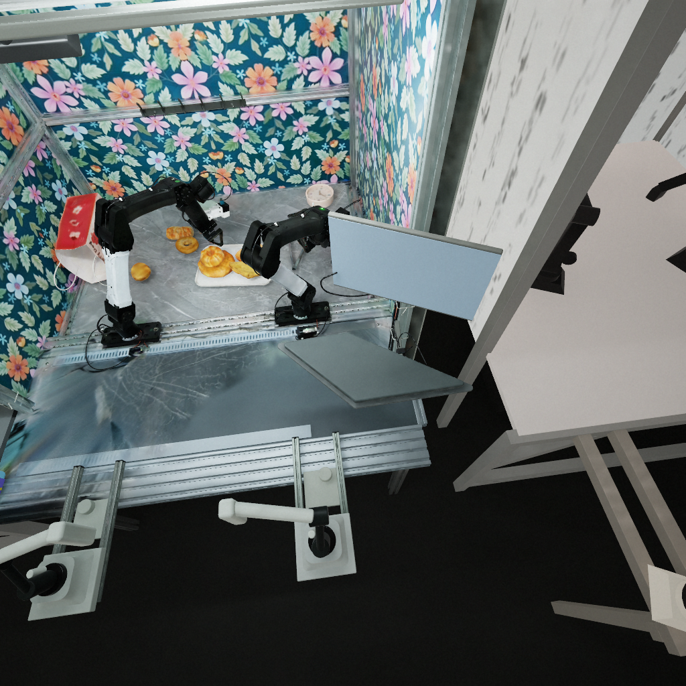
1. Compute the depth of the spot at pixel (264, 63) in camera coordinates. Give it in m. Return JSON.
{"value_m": 1.37}
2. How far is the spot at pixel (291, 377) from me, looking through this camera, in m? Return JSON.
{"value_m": 1.24}
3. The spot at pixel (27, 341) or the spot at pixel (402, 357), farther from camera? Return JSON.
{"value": "spot at pixel (27, 341)"}
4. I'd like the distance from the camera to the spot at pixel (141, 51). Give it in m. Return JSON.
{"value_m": 1.30}
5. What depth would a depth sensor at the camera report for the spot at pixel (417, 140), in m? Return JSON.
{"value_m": 0.77}
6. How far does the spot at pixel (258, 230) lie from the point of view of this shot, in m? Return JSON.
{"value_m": 1.02}
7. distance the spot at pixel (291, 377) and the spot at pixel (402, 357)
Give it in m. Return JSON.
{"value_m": 0.50}
